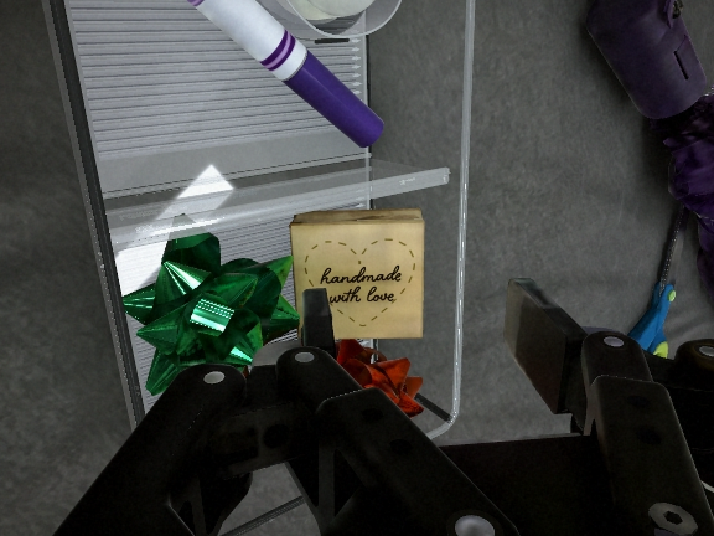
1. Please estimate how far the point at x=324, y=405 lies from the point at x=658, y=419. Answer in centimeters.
5.4
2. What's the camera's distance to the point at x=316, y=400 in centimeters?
10.4
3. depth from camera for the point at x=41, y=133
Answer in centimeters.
17.8
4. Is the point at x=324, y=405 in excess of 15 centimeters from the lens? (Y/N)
N.
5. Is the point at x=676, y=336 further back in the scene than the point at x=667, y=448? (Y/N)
Y.
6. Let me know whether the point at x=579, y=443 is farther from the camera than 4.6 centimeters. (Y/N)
Y.
